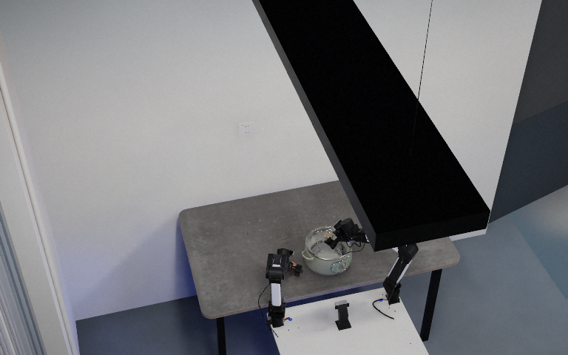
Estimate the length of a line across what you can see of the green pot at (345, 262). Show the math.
Actual size ≈ 23.2 cm
Edge pixels: (304, 258), (348, 265)
Apparent size = √((348 − 304)² + (265 − 258)²) = 45 px
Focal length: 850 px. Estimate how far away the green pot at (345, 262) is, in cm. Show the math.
Depth = focal length × actual size / apparent size = 850 × 23.2 / 45 = 438.2 cm
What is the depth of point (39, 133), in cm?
412.8
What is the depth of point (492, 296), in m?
5.252
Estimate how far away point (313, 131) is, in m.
4.612
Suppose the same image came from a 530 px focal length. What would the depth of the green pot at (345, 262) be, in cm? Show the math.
Depth = focal length × actual size / apparent size = 530 × 23.2 / 45 = 273.2 cm
